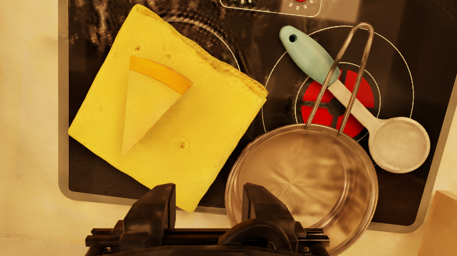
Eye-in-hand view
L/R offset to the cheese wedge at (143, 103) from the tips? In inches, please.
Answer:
left: 1.4
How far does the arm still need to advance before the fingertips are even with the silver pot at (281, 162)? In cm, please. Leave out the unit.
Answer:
5.3
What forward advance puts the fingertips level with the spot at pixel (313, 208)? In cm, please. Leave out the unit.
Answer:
5.3
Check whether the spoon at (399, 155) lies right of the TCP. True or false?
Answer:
True.
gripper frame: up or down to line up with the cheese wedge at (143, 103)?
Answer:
up
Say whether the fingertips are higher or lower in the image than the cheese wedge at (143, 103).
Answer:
Lower.
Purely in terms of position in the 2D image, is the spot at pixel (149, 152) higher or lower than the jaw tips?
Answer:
Higher.
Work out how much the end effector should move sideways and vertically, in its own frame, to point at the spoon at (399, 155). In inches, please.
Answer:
right: 5.4, up: 0.6
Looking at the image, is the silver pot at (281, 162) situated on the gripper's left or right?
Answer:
right
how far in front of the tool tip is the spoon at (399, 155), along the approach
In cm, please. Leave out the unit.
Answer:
5.1
